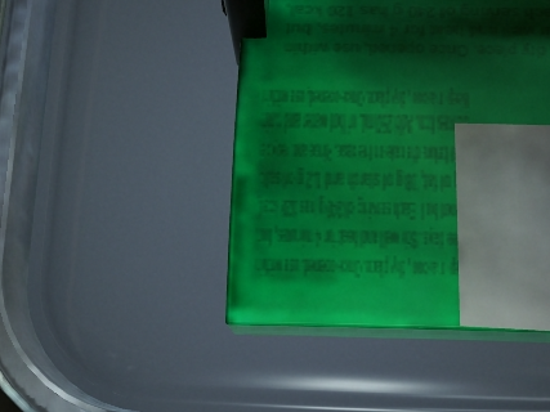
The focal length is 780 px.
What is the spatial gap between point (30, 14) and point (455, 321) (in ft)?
0.346

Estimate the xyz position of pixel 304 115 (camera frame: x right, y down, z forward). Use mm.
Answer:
(5, -16, 139)

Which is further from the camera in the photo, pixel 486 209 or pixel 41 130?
pixel 41 130

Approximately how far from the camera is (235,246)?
5.25 inches

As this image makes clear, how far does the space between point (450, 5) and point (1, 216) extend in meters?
0.094

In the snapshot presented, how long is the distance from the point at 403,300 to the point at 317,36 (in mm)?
50

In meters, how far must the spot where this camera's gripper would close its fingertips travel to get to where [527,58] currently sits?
0.030

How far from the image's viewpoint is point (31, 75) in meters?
0.164

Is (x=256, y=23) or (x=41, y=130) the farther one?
(x=41, y=130)

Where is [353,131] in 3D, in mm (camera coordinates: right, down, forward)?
(14, -13, 137)

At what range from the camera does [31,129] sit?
0.540 ft

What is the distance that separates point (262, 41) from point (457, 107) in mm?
37

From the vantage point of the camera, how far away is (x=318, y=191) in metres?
0.135

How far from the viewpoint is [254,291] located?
131 millimetres

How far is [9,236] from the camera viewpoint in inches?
6.03

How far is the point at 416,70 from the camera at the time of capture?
0.140 metres

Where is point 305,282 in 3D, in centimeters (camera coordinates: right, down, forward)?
(0.5, 1.3, 13.1)

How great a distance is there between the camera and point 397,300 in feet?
0.427

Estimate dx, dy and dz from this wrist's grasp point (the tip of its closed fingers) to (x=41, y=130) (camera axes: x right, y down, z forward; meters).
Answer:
(-0.087, 0.018, 0.003)

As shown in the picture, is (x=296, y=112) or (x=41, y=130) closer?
(x=296, y=112)

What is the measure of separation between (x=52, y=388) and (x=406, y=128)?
0.080 metres

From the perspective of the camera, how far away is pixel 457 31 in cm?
14.2
